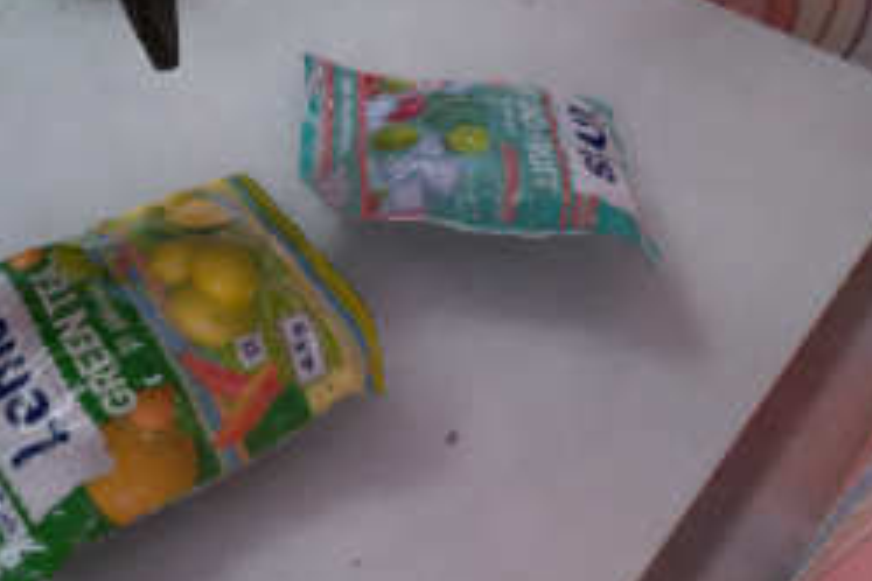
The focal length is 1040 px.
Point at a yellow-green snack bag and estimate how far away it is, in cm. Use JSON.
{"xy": [57, 386], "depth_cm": 32.3}
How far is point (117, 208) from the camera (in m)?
0.436
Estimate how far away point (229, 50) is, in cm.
52.7
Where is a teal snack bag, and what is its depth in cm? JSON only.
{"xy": [407, 173], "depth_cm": 40.8}
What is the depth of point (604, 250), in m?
0.444
